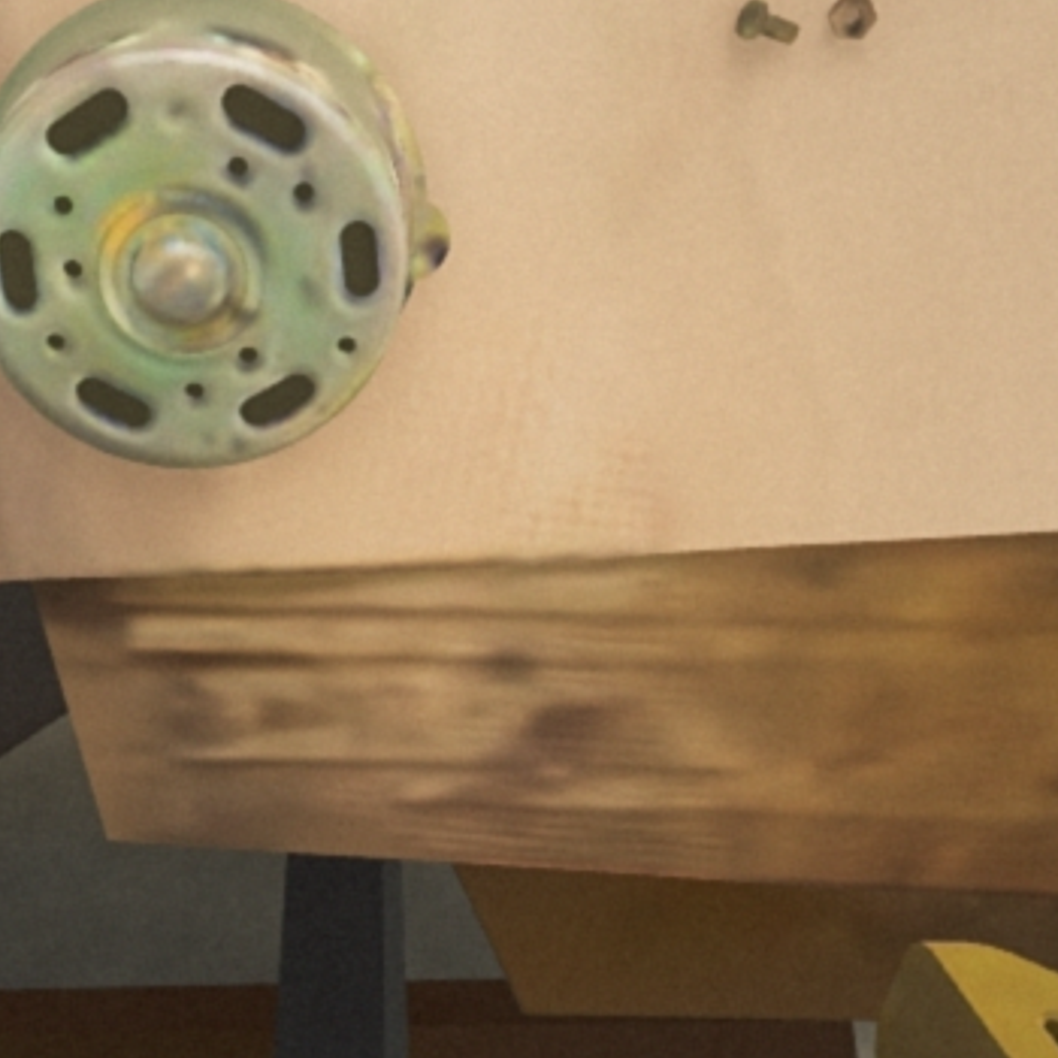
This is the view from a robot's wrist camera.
Query: Determine whether the motor housing at pixel (179, 237) is narrower than 1 inch. (Y/N)
Result: N
Query: Please tell me the depth of the motor housing at pixel (179, 237) as seen from the camera. Report lengths in inches. Digits only.
Result: 10.1
